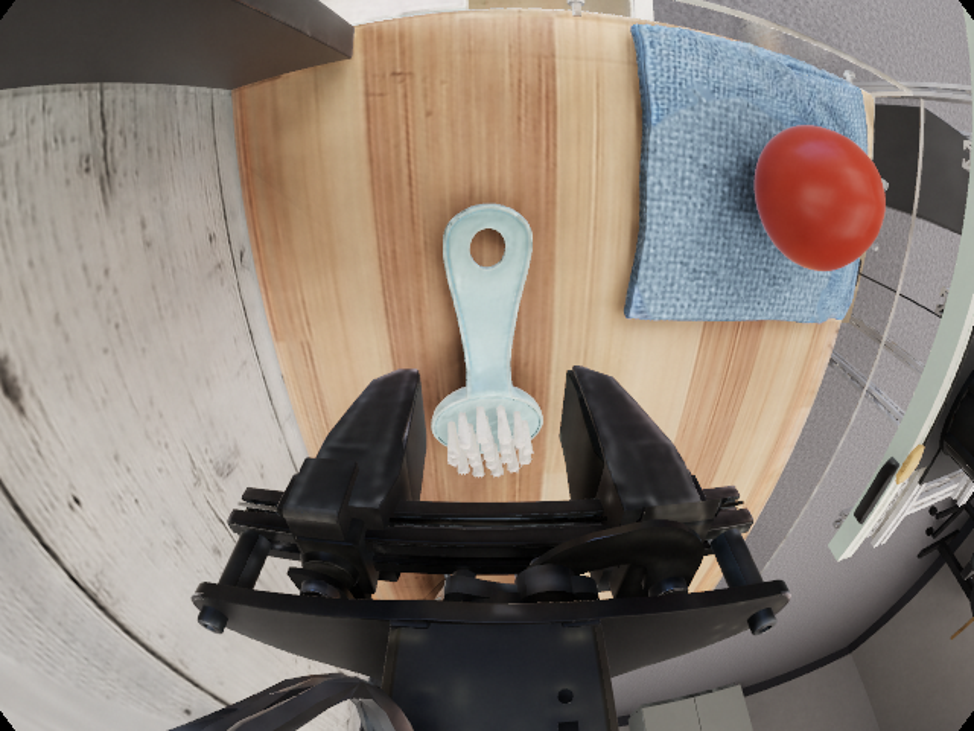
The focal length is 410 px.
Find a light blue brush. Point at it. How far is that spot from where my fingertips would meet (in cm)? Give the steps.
Where the fingertips would meet: at (491, 403), depth ~ 10.6 cm
Light blue brush: at (506, 410), depth ~ 14.3 cm
Forward = object depth - fingertip depth = 14.3 - 10.6 = 3.7 cm
Right of the fingertips ~ 0.5 cm
Down from the fingertips ~ 0.6 cm
Total distance = sqrt(forward**2 + right**2 + down**2) = sqrt(3.7**2 + 0.5**2 + 0.6**2) = 3.8 cm
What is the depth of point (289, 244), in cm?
13.2
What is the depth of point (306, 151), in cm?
11.6
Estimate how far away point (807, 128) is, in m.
0.079
